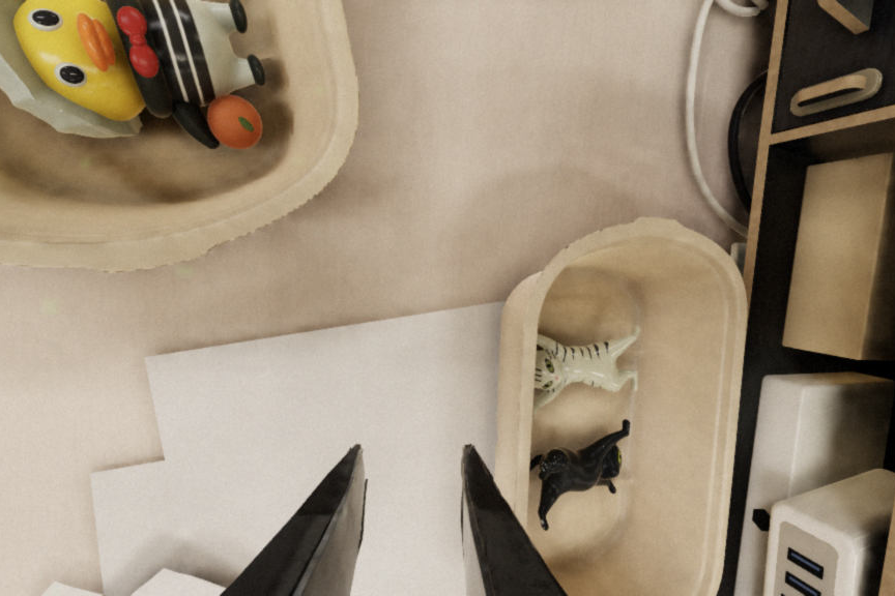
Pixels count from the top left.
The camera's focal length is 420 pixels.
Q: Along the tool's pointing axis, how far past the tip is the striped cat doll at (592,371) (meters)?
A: 0.077 meters
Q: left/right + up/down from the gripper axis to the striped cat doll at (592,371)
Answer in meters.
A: 0.072 meters to the right; 0.033 meters down
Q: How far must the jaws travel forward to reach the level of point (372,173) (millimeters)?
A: 95 millimeters
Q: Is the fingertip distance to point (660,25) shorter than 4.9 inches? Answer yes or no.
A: no
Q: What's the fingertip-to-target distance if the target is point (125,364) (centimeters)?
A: 10.7 centimeters
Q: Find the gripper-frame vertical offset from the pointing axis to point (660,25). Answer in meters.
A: 0.110 meters up
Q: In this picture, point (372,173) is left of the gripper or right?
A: left
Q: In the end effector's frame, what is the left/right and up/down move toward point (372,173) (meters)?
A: 0.020 meters to the left; 0.052 meters up
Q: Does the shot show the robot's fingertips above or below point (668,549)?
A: above
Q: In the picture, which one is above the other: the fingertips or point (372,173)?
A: point (372,173)
